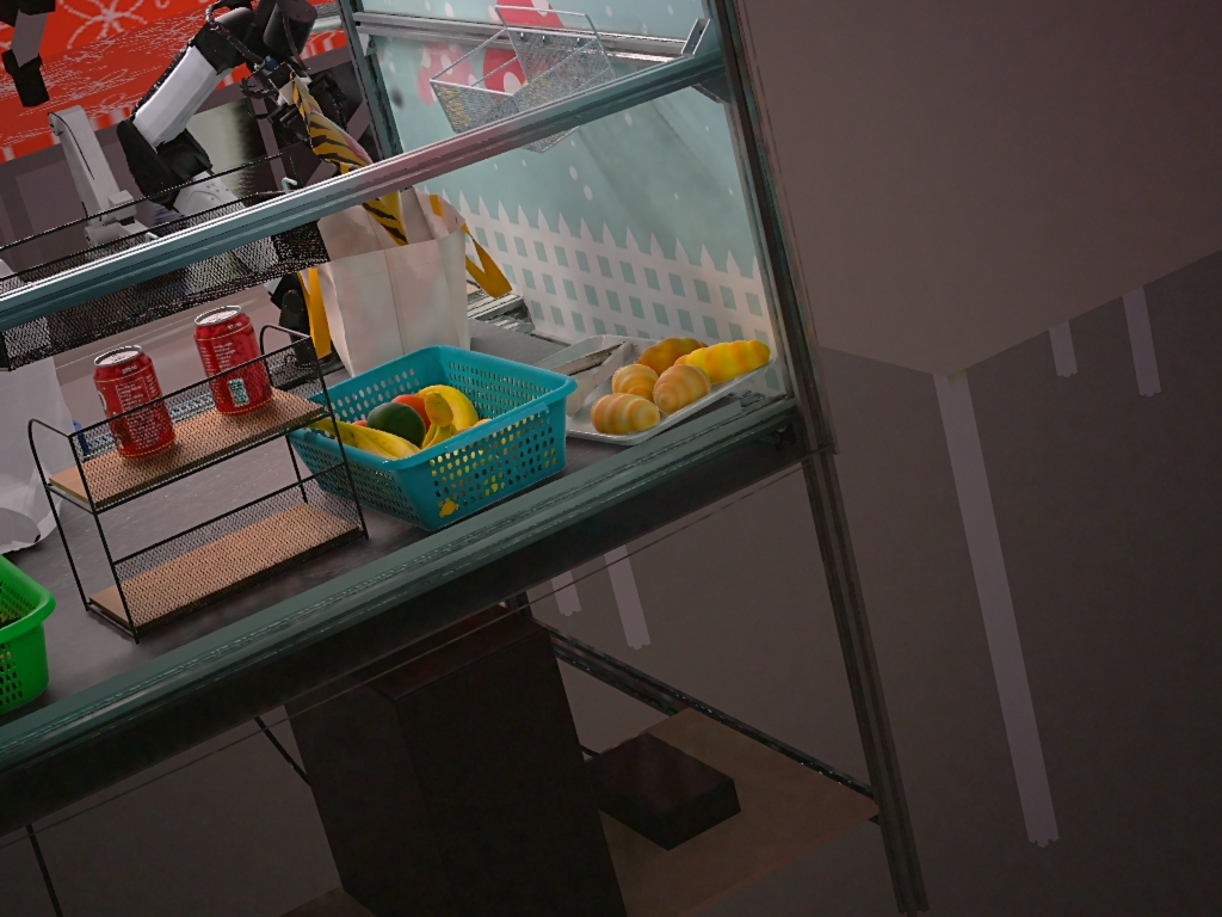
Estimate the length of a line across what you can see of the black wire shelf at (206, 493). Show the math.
Real span ≈ 24.4 cm
Opposite edges: (167, 394), (245, 590)
Span in the image = √((245 − 167)² + (590 − 394)²) = 211 px
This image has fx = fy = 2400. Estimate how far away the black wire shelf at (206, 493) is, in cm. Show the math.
Depth = focal length × real span ÷ span in the image = 2400 × 24.4 ÷ 211 = 277.5 cm
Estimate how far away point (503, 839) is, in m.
2.837
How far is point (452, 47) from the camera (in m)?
3.391
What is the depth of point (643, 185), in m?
3.066
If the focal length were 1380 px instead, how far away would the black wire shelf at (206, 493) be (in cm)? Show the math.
Depth = focal length × real span ÷ span in the image = 1380 × 24.4 ÷ 211 = 159.6 cm
